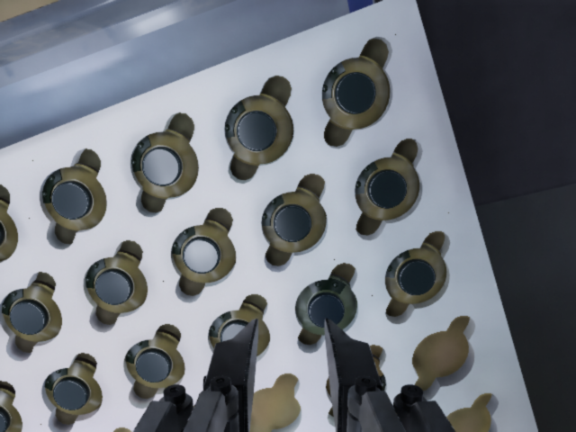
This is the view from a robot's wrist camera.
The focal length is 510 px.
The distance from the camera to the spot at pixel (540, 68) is 56.0 cm.
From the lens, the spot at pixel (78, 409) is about 26.3 cm away.
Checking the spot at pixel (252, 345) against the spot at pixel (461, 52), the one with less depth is the spot at pixel (252, 345).
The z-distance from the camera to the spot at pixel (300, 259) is 24.4 cm.
